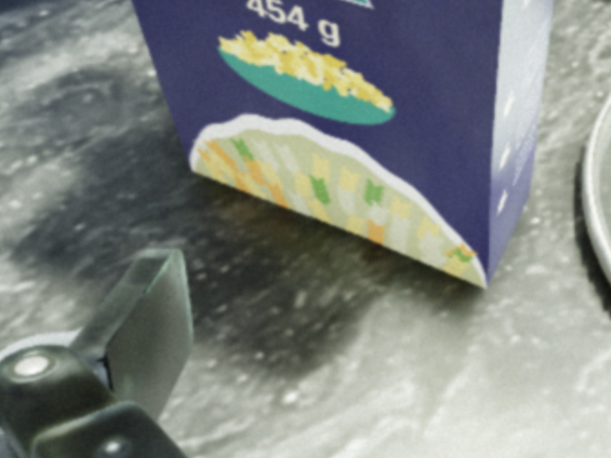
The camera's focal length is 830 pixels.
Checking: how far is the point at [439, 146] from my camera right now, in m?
0.207m.
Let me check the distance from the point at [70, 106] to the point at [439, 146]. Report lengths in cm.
16.2cm.
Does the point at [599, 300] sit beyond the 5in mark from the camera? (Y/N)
Y.
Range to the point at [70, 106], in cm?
31.7cm.
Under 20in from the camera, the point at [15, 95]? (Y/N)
Y.
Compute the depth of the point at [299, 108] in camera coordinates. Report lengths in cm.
22.9cm.
